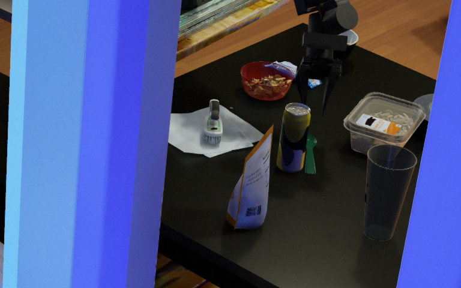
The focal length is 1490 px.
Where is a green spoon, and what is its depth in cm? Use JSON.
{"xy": [309, 156], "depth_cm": 313.1}
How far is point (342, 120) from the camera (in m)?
3.303
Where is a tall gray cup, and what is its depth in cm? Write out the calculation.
Location: (396, 173)
Edges: (387, 239), (392, 144)
Apparent span = √((392 − 387)² + (239 − 144)²) = 95 px
Actual span ≈ 18.6 cm
Distance from the camera = focal length × actual span / apparent span = 1490 × 18.6 / 95 = 291.7 cm
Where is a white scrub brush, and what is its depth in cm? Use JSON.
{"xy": [213, 114], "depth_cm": 312.6}
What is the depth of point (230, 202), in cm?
286.4
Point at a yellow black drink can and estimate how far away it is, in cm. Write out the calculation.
Location: (290, 138)
Edges: (288, 173), (298, 103)
Apparent span = √((298 − 288)² + (173 − 103)²) = 71 px
Actual span ≈ 14.7 cm
Distance from the camera = focal length × actual span / apparent span = 1490 × 14.7 / 71 = 308.5 cm
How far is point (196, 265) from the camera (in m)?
2.894
